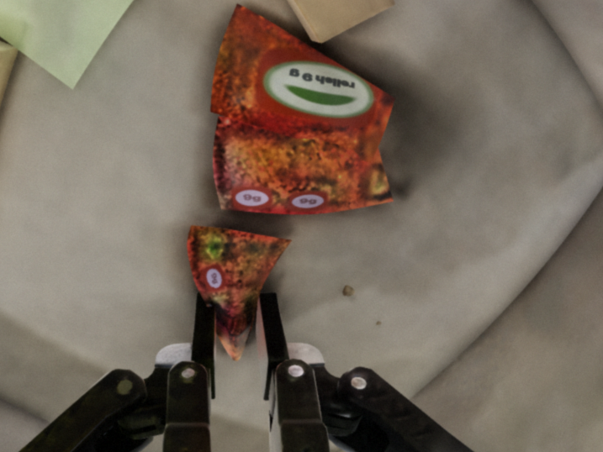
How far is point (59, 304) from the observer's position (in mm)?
138

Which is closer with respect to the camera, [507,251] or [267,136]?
[267,136]

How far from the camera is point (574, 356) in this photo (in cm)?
14.3

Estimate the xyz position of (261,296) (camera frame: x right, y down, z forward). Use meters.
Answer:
(-0.015, 0.026, 0.147)

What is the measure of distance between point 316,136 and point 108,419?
4.00 inches

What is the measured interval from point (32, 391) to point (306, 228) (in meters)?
0.166

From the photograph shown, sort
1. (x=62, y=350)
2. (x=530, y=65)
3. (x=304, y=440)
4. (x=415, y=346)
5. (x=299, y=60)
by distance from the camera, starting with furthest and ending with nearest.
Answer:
(x=415, y=346) > (x=62, y=350) > (x=530, y=65) > (x=299, y=60) > (x=304, y=440)

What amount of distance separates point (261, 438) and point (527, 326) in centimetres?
15.3

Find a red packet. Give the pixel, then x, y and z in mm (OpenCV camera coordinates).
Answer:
(260, 156), at (-12, -21, 119)

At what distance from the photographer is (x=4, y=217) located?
0.117m

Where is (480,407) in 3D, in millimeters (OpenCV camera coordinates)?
(91, 86, 169)

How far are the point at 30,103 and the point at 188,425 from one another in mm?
109

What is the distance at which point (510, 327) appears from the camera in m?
0.178

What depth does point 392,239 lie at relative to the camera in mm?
151

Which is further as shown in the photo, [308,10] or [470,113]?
[470,113]

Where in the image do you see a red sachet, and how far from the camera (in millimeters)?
(231, 267), 135 millimeters

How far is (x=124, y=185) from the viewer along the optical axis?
0.399 ft

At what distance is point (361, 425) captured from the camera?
0.121m

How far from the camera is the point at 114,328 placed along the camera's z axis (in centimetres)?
14.9
